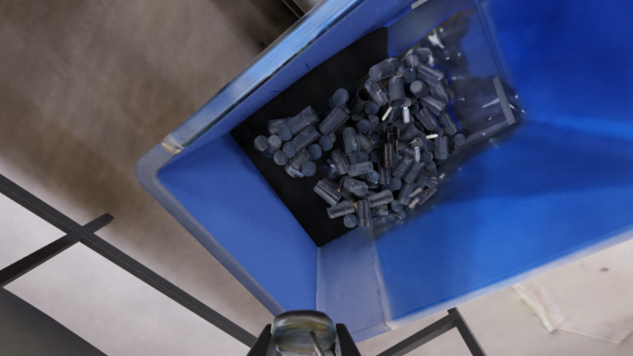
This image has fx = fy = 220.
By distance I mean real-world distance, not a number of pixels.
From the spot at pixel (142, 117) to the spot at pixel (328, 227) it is 0.796 m.
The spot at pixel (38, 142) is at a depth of 0.832 m.
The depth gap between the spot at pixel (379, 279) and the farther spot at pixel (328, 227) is 0.121 m.
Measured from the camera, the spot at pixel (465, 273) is 0.304 m away.
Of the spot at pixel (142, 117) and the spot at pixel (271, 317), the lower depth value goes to the spot at pixel (142, 117).
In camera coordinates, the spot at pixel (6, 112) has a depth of 0.794 m.
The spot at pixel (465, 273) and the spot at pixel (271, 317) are 1.099 m apart.
